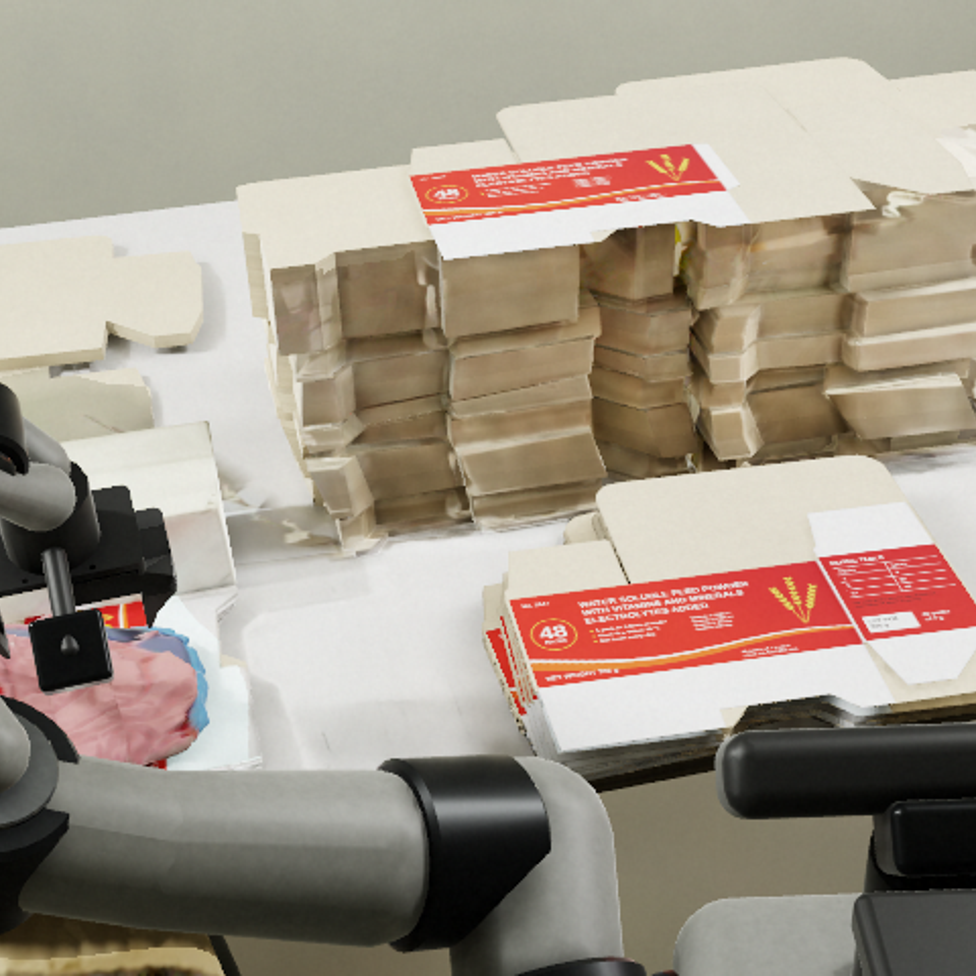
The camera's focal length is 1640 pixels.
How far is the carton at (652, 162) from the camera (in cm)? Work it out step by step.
Actual size ≈ 41.9 cm
Endpoints: (410, 190), (927, 131)
Size in pixels = √((927 - 410)² + (190 - 131)²) = 520 px
Depth = focal length × actual size / size in pixels = 1640 × 41.9 / 520 = 132.1 cm
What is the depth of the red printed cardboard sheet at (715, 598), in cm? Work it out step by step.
Actual size ≈ 32.5 cm
Endpoints: (514, 627), (953, 565)
Size in pixels = √((953 - 514)² + (627 - 565)²) = 443 px
Depth = focal length × actual size / size in pixels = 1640 × 32.5 / 443 = 120.3 cm
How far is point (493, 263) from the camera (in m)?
1.20
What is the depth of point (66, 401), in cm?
148.5
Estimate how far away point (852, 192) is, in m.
1.23
